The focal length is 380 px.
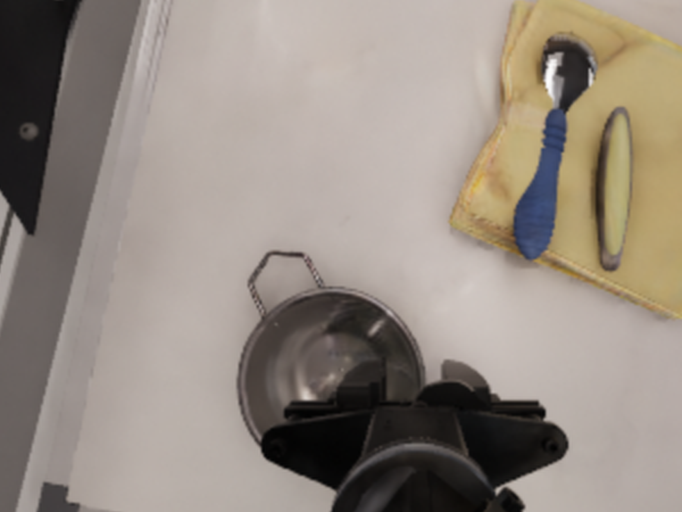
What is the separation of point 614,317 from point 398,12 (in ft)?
0.75

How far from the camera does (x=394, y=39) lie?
0.762 feet

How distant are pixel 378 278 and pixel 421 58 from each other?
0.456 ft

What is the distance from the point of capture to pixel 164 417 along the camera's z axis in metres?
0.25

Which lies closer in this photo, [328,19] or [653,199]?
[653,199]

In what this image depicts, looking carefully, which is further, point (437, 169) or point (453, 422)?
point (437, 169)

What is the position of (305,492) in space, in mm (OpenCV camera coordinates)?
(-17, 140, 232)

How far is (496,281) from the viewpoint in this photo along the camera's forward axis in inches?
8.39

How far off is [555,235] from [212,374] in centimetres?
21.9

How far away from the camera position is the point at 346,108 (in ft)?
0.78

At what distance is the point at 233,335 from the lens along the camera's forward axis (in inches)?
9.65

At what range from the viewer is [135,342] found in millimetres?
258

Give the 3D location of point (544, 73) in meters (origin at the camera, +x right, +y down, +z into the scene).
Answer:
(0.114, -0.102, 0.191)

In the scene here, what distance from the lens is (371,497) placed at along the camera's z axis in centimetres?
8.1

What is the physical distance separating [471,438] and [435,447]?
0.05 metres

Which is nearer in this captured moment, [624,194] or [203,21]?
[624,194]

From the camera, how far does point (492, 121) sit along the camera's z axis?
21.7cm
